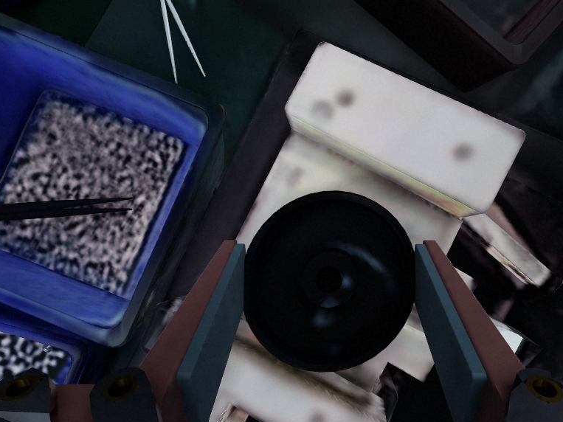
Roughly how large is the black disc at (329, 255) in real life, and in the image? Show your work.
Real size ≈ 6.1 cm
Edge pixels: (329, 191), (329, 371)
Size in pixels = 371 - 191 = 180 px
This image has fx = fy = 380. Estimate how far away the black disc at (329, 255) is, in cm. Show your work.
Depth = focal length × real size / size in pixels = 380 × 6.1 / 180 = 12.9 cm
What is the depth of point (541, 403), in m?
0.067
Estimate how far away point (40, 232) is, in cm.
23.5
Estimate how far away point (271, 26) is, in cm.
25.7
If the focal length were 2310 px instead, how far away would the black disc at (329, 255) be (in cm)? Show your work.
Depth = focal length × real size / size in pixels = 2310 × 6.1 / 180 = 78.3 cm
